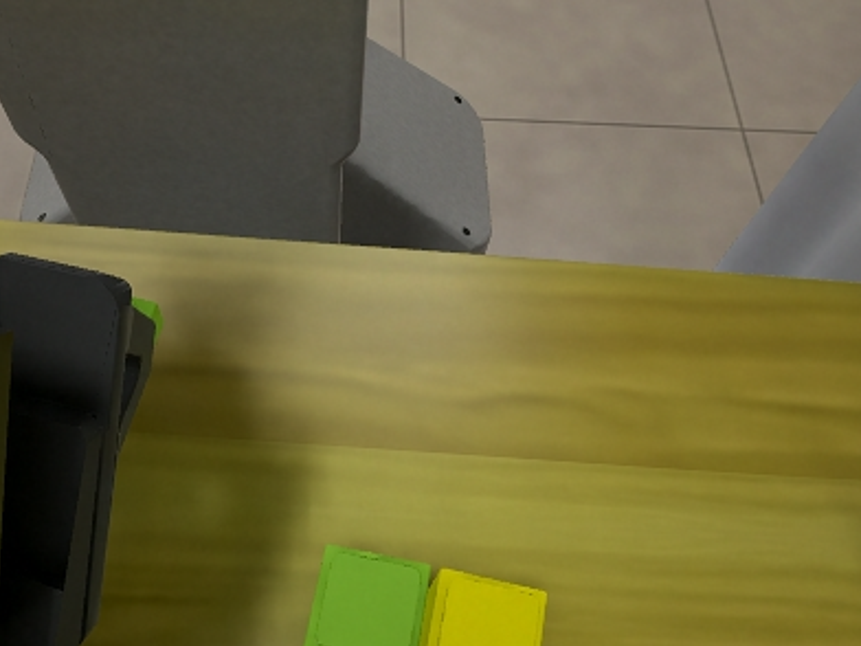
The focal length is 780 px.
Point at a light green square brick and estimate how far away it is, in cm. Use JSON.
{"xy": [378, 607], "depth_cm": 21.9}
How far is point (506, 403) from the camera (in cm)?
29.6
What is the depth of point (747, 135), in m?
1.379
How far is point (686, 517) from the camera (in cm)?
28.1
